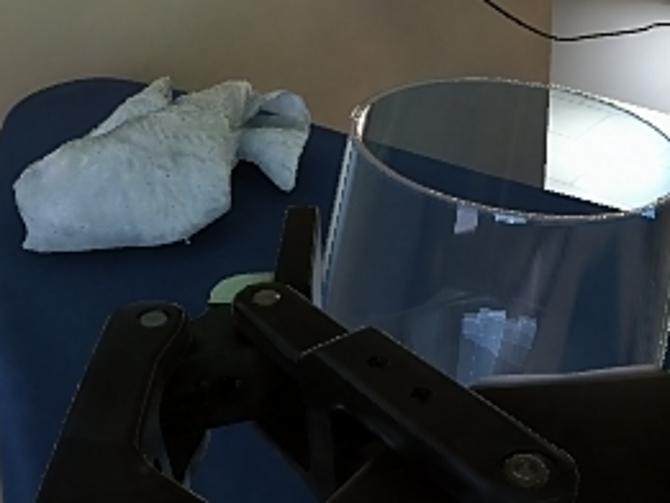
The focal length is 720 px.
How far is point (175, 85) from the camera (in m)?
0.605
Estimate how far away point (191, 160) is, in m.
0.298
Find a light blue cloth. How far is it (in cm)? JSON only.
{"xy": [124, 170], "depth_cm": 28.4}
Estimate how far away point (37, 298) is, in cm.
26.9
